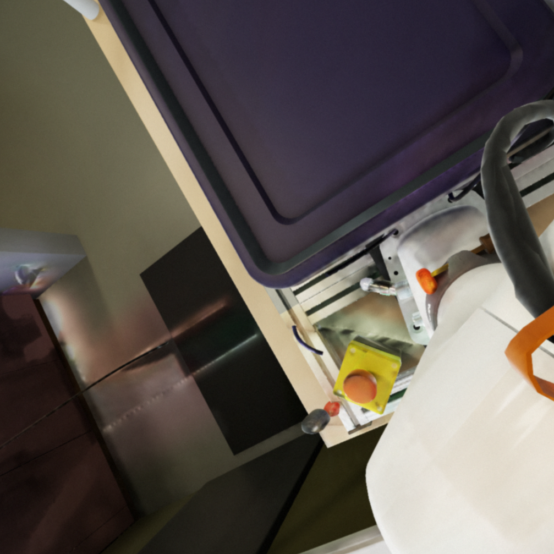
which farther the spot at <115, 9> or the spot at <333, 194>:
The spot at <115, 9>
depth reading for the stop button seen at <371, 362>:
49.2 cm
depth reading for the spot at <345, 107>:
40.6 cm
distance from camera to the spot at <324, 77>:
41.3 cm
lens-to-spot at <248, 429> distance:
153.9 cm
the spot at <389, 461>/the spot at <222, 179> closer to camera:
The spot at <389, 461>
Euclidean distance the stop button seen at <371, 362> to the spot at <389, 461>:
31.8 cm
distance from the spot at <248, 429> to the spot at <324, 77>:
142.1 cm
